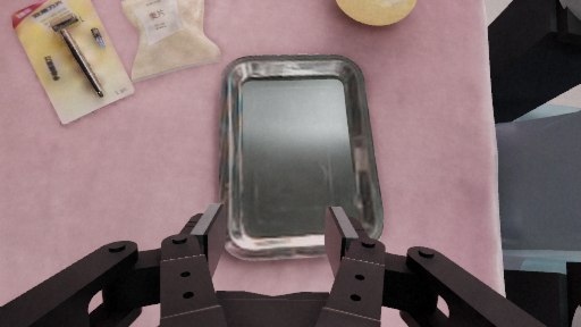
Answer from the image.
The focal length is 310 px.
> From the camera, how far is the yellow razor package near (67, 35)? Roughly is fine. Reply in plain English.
Looks like 16 in.
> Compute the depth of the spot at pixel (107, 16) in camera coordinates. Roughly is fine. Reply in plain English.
The camera is 17 in from the spot at pixel (107, 16).
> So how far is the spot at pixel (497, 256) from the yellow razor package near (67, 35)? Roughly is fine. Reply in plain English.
Best guess: 24 in.
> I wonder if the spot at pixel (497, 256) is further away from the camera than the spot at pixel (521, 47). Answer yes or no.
no
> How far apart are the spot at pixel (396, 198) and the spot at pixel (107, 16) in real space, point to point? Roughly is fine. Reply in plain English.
I get 18 in.
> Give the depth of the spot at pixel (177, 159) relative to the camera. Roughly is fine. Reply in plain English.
I'd estimate 15 in.
